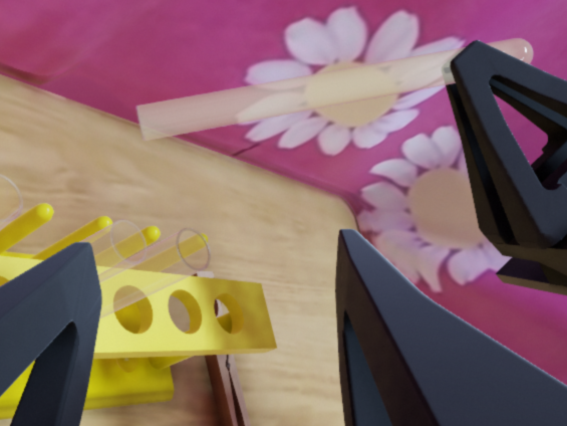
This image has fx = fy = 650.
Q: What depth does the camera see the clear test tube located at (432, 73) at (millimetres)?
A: 253 mm, roughly.
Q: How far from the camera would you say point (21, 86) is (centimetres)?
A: Approximately 40.8 cm.
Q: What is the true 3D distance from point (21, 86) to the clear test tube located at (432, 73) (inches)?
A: Straight line: 10.7 in.
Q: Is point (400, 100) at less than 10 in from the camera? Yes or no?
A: No.
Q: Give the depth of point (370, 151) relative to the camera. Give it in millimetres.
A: It's about 604 mm away.
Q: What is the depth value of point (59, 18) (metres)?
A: 0.343 m.
